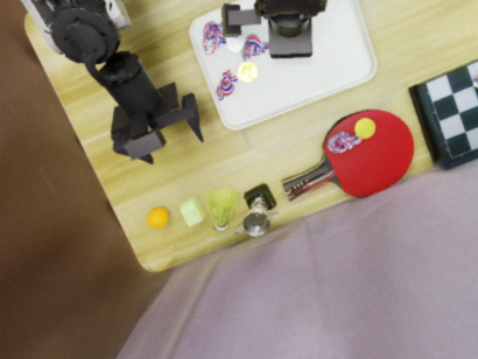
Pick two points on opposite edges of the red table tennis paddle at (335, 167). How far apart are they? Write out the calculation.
Actual size ≈ 27.4 cm
Opposite edges: (284, 193), (410, 130)
Size in pixels = √((410 − 284)² + (193 − 130)²) = 141 px
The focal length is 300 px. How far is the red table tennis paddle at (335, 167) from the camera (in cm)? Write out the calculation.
Depth = focal length × actual size ÷ size in pixels = 300 × 27.4 ÷ 141 = 58.3 cm
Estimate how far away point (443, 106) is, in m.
0.536
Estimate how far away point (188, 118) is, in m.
0.434
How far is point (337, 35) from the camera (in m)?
0.561
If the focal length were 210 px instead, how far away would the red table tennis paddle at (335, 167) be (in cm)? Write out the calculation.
Depth = focal length × actual size ÷ size in pixels = 210 × 27.4 ÷ 141 = 40.8 cm
